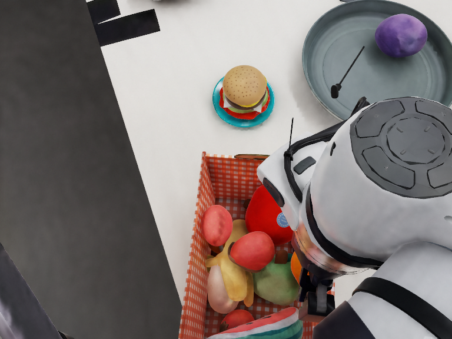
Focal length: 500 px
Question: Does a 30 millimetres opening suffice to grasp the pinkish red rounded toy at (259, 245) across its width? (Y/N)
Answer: N

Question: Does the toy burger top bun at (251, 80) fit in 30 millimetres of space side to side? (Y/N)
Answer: N

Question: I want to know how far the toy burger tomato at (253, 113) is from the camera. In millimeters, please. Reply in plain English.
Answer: It's about 763 millimetres away.

